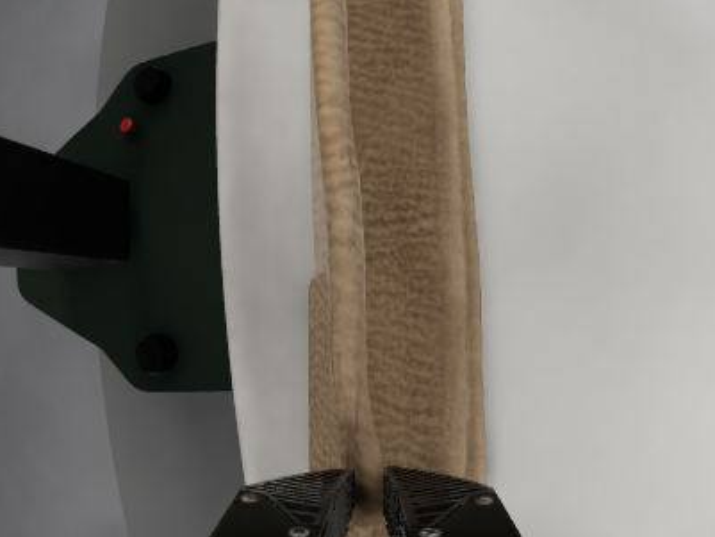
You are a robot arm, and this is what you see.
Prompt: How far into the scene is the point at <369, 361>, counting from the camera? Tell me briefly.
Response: 25.2 cm or so.

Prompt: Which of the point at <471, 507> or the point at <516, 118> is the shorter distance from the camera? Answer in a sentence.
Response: I'd say the point at <471, 507>.

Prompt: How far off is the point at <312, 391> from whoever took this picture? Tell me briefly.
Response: Maybe 24.0 cm.

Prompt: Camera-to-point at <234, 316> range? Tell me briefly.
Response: Approximately 28.4 cm.

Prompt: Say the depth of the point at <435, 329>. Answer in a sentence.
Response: The point at <435, 329> sits about 24.9 cm away.

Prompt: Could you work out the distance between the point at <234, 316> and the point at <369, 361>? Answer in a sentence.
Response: I'd say 8.5 cm.

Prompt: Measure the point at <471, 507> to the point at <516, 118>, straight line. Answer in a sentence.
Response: It's about 20.7 cm.

